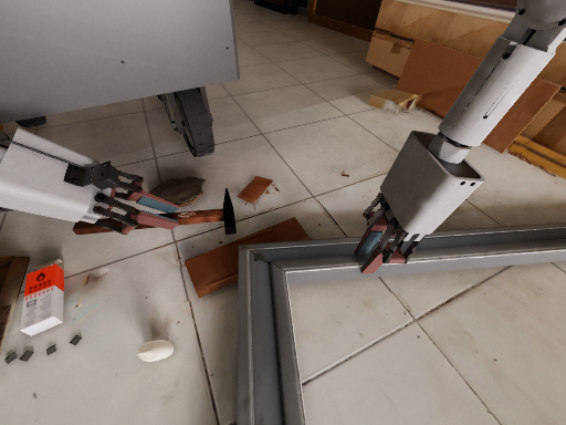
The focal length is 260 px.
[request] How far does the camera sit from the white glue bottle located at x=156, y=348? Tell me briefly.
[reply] Its depth is about 326 mm.
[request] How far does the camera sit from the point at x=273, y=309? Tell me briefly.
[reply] Its depth is about 351 mm.
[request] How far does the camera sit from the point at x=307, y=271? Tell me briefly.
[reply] Its depth is about 383 mm.
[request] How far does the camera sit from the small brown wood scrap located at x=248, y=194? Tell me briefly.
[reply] Its depth is about 569 mm.
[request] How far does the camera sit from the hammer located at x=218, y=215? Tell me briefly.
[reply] Its depth is about 432 mm.
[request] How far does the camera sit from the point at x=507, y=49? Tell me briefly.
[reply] Its depth is about 191 mm.
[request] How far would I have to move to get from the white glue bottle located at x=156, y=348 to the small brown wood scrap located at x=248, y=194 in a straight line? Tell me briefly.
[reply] Best guess: 334 mm.
